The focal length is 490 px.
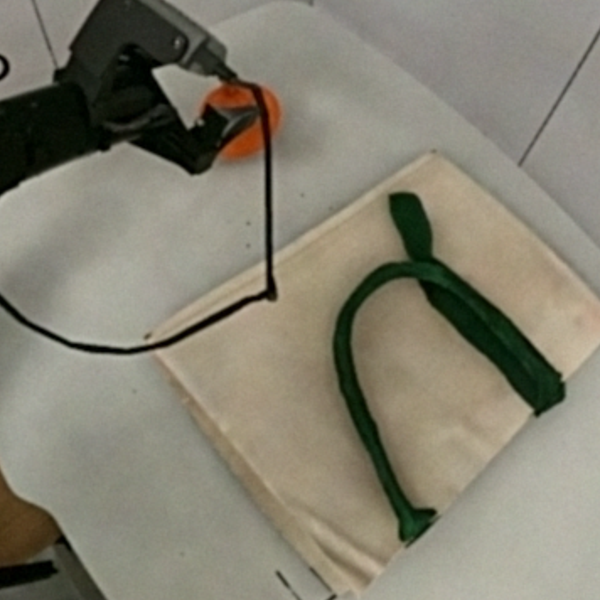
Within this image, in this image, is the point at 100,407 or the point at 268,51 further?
the point at 268,51

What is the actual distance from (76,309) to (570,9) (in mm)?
530

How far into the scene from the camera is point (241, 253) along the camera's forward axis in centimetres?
44.0

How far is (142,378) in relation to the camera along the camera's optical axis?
39.4 cm

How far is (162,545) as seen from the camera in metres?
0.338

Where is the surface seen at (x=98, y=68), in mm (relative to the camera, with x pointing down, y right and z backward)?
(-144, -123, -260)

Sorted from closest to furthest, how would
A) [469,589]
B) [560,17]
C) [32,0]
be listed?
[469,589] → [560,17] → [32,0]

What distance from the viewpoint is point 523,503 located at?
34.4 cm

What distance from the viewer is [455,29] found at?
0.466m

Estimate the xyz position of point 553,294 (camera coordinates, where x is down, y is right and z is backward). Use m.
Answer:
(-0.009, 0.215, -0.376)

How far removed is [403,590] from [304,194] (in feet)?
1.194

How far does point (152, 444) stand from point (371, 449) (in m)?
0.178

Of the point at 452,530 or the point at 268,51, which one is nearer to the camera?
the point at 452,530

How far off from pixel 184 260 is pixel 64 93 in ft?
0.667

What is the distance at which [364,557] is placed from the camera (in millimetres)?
277

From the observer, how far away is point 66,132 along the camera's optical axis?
0.267m

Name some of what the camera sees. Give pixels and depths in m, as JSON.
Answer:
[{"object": "cream bag", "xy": [316, 385], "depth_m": 0.363}]

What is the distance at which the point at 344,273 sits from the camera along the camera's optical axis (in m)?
0.413
